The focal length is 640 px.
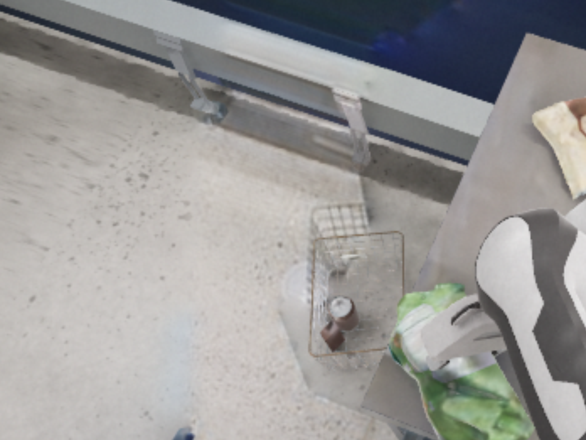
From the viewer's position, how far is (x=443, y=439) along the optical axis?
69.4cm

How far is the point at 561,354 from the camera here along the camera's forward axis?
377 millimetres

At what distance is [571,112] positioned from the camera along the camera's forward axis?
79.9 cm

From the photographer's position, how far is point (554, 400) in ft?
1.206

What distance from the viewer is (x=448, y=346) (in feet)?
1.965

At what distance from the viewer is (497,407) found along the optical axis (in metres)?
0.679

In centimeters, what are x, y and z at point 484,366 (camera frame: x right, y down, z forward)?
(22.3, 16.6, 69.7)

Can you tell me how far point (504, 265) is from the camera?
0.462m

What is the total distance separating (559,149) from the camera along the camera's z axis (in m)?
0.836

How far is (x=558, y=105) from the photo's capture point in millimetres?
817

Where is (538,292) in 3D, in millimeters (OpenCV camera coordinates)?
(176, 51, 424)
